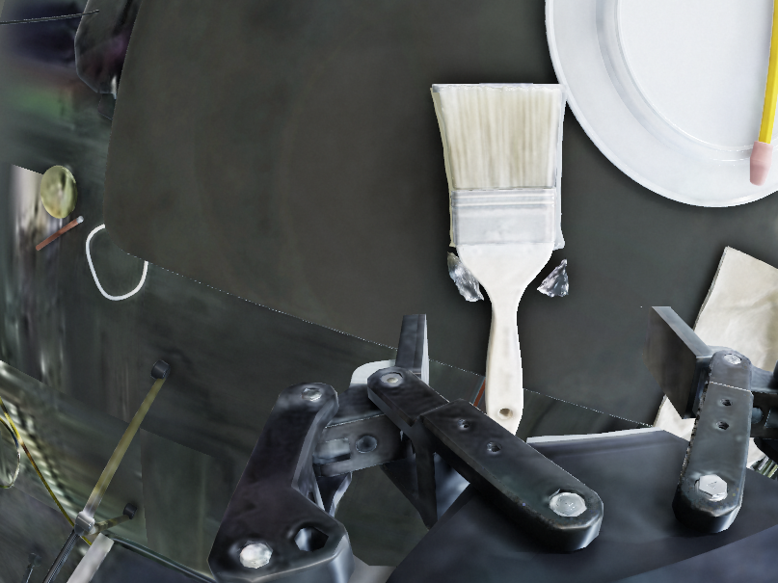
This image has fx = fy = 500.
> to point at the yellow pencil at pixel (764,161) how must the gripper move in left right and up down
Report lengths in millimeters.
right: 131; up: 56
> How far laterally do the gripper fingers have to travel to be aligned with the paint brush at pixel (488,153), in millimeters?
left: 10
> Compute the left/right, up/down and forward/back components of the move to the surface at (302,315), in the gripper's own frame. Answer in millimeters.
left: 110; down: 37; forward: 91
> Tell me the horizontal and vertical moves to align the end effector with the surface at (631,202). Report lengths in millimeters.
right: 67; up: 25
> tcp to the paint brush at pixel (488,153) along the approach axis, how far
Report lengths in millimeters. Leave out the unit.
78
